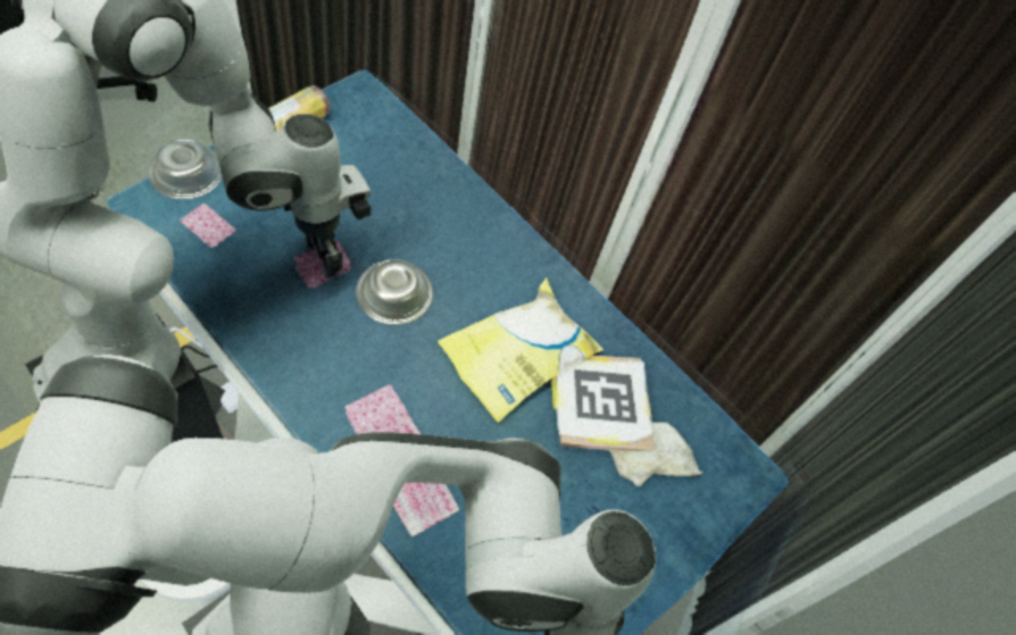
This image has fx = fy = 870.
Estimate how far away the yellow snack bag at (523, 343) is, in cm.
158.9
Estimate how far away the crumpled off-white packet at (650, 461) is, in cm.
152.8
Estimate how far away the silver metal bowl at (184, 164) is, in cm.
161.2
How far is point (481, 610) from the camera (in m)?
0.820
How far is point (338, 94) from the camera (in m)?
1.788
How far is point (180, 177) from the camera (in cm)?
158.8
